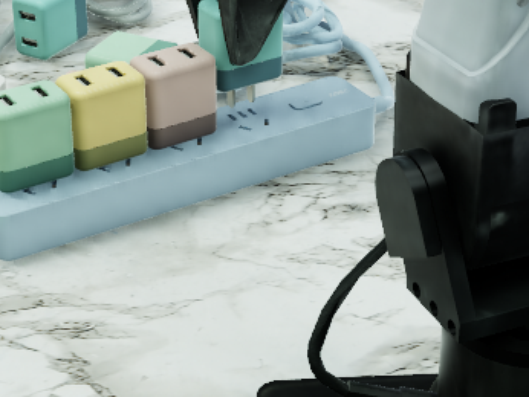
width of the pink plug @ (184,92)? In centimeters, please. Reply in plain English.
3.9 cm or so.

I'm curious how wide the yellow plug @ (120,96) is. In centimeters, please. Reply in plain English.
Roughly 4.0 cm.

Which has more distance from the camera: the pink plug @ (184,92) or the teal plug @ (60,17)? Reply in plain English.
Looks like the teal plug.

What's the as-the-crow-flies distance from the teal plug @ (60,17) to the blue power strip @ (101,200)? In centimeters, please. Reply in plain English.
About 21.9 cm.

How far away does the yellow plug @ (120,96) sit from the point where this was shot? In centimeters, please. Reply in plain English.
73.0 cm, roughly.

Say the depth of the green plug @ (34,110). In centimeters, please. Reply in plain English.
70.7 cm.

